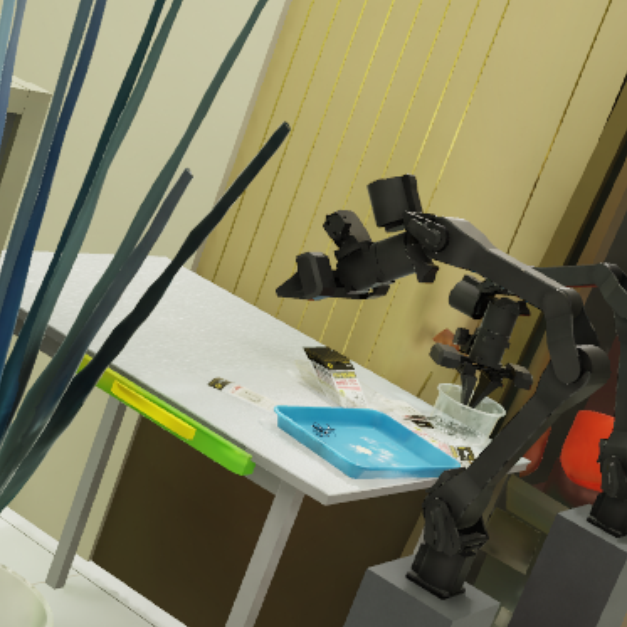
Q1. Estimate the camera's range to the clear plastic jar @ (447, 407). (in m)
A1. About 2.73 meters.

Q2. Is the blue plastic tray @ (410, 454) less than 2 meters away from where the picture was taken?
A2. Nope.

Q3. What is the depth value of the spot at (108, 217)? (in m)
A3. About 3.46 meters.

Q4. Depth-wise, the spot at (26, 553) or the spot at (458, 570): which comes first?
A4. The spot at (458, 570).

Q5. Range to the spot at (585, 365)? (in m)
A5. About 1.90 meters.

